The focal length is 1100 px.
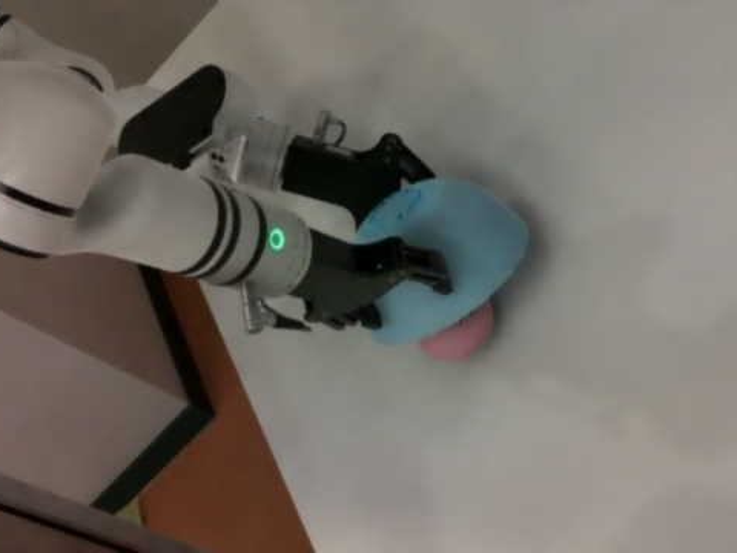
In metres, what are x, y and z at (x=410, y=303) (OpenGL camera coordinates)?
(0.031, -0.020, -0.806)

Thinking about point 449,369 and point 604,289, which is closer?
point 604,289

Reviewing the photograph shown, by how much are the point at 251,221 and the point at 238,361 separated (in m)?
0.427

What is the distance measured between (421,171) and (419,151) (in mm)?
105

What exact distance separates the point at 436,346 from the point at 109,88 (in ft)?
1.183

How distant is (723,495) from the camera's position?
2.256 ft

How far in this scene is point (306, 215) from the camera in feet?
3.522

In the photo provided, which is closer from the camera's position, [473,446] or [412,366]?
[473,446]

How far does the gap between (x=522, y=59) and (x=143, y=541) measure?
2.056 ft

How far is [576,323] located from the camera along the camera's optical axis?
81.4 centimetres

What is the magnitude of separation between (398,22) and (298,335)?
0.345 metres

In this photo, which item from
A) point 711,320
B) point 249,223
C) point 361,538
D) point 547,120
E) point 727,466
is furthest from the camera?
point 547,120

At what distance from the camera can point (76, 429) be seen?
6.847ft

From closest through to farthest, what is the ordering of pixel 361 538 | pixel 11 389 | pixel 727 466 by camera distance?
pixel 727 466 → pixel 361 538 → pixel 11 389

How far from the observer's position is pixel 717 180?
0.792 meters

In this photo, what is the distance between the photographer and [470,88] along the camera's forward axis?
39.47 inches

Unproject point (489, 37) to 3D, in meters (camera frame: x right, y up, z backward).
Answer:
(0.111, 0.220, -1.017)

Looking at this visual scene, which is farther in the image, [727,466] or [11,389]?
[11,389]

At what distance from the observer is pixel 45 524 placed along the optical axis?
3.404 feet

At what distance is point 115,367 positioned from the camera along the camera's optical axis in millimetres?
2035

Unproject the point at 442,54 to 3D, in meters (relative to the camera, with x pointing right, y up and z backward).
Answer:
(0.071, 0.211, -1.049)

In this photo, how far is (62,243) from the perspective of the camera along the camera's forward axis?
0.545 metres

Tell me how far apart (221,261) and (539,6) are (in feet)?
1.629
